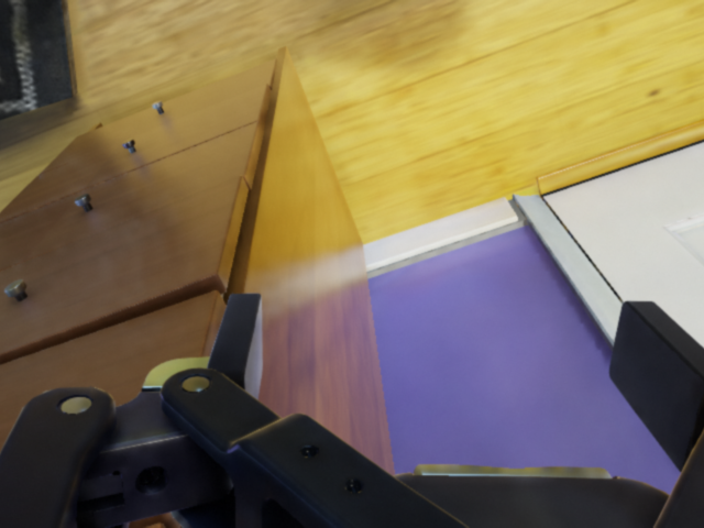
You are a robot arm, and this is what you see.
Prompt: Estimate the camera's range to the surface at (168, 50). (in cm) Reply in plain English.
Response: About 110.5 cm from the camera.

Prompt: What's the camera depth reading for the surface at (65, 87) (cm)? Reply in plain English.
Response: Roughly 109.5 cm.

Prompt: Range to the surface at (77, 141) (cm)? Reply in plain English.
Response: The depth is 103.5 cm.

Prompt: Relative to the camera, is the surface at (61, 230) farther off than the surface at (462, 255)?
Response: No.

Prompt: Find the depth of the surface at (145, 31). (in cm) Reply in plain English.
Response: Approximately 108.9 cm.

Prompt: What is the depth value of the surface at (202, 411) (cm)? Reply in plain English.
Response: I'd estimate 10.4 cm.

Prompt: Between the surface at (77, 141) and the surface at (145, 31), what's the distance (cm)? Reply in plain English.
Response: I'd say 21.8 cm.

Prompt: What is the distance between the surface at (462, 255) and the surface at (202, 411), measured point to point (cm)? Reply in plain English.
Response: Estimated: 109.7 cm.

